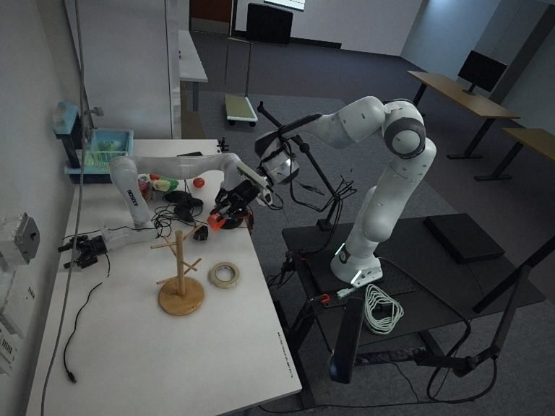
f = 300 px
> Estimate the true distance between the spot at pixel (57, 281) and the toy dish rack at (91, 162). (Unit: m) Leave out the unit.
0.65
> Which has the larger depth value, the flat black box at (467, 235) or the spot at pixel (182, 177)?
flat black box at (467, 235)
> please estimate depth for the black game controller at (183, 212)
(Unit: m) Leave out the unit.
1.41
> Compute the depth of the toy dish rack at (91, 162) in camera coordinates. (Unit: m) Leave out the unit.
1.51
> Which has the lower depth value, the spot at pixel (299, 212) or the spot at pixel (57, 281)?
spot at pixel (57, 281)
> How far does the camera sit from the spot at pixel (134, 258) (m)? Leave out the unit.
1.23
